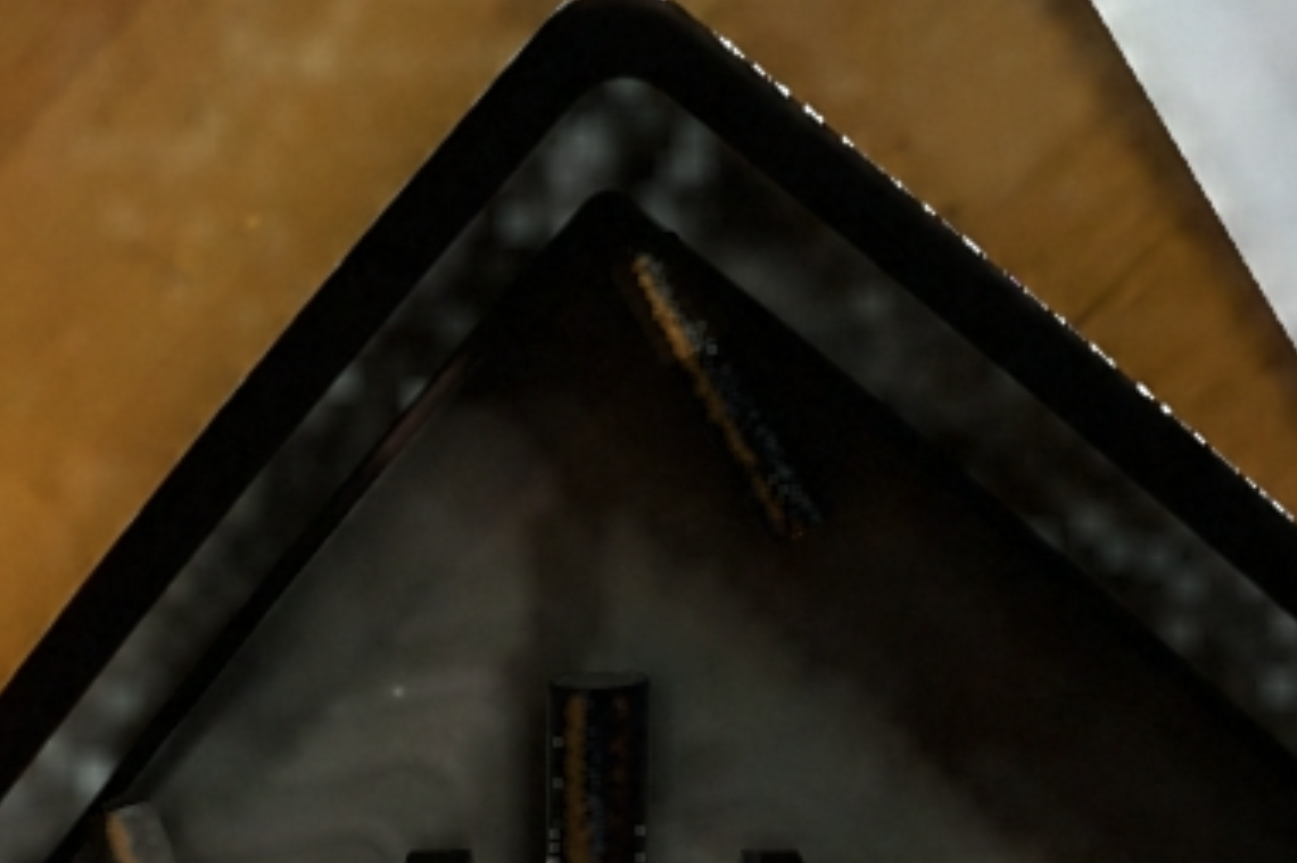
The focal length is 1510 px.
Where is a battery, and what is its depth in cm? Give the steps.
Pixel: (619, 735)
Opposite edges: (546, 849), (648, 849)
Size in the image = 648 - 546 = 102 px
True size ≈ 1.4 cm
Distance from the camera = focal length · true size / size in the image = 1510 · 1.4 / 102 = 20.7 cm
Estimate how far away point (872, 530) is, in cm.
20.3
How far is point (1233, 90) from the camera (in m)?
0.199
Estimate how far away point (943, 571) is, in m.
0.204
